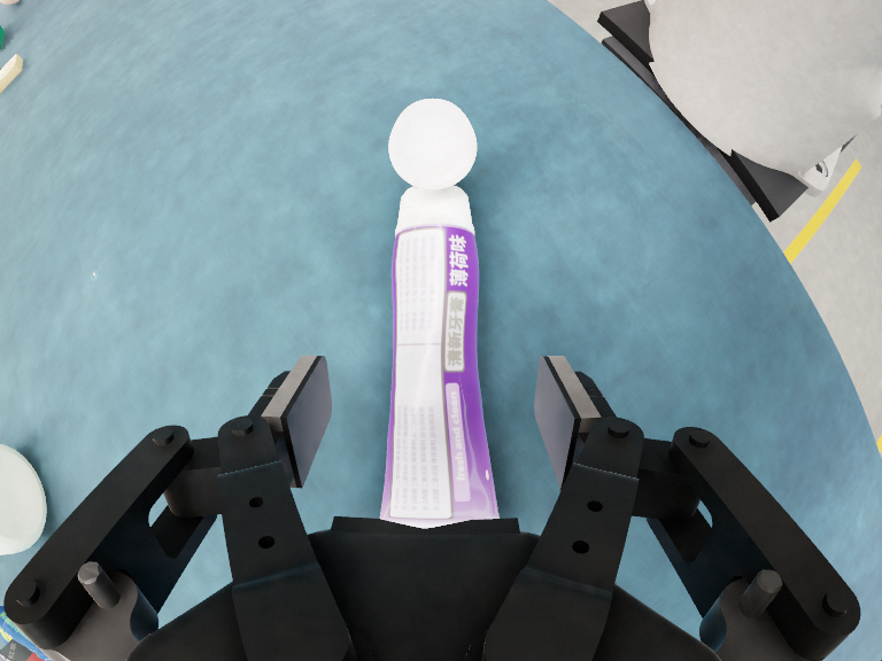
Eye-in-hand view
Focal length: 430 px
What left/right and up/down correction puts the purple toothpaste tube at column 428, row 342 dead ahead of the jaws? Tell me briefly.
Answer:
Just 0.2 cm to the left and 0.2 cm up.
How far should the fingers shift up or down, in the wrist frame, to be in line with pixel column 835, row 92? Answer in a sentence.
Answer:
Shift 12.9 cm up to line up.
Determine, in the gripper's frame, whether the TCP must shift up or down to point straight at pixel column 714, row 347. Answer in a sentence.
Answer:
To aim directly at pixel column 714, row 347, the end effector must shift, in its own frame, down.
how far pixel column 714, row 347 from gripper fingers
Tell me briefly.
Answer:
approx 15.4 cm
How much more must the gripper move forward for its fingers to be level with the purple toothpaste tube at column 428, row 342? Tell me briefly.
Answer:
About 2.7 cm, forward only.
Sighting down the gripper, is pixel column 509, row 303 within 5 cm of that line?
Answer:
Yes
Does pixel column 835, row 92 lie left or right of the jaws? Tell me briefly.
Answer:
Pixel column 835, row 92? right.
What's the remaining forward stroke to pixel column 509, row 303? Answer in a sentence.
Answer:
That'd be 6.7 cm.
